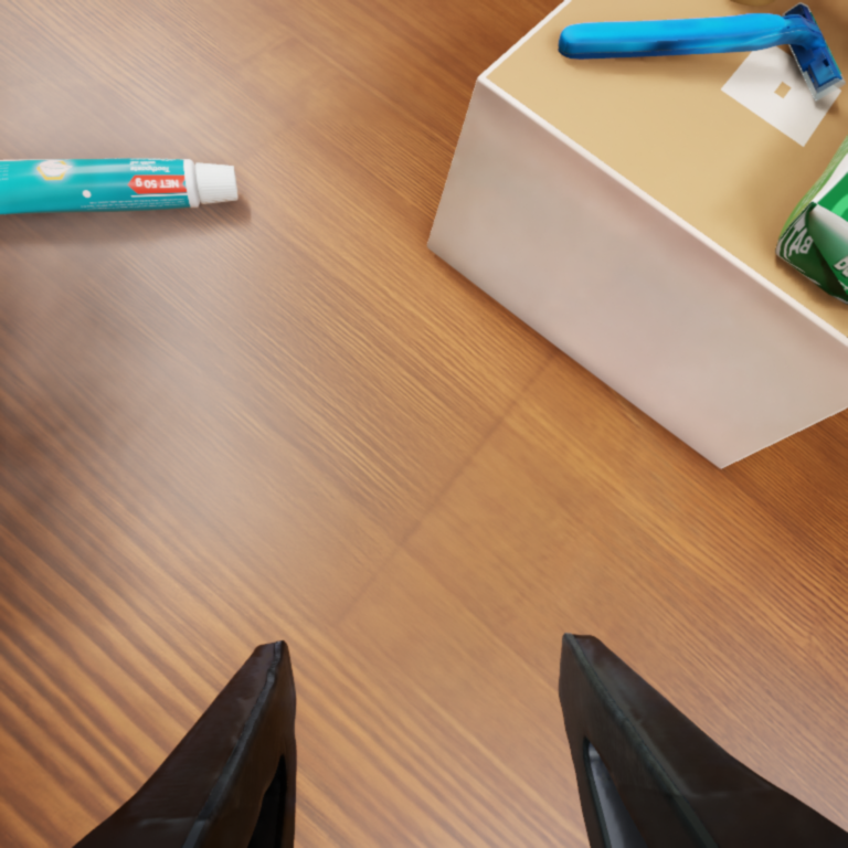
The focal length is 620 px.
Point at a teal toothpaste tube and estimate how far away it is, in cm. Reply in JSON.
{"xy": [72, 189], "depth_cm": 27.3}
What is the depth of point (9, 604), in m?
0.230
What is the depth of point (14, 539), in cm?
23.8
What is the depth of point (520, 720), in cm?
24.7
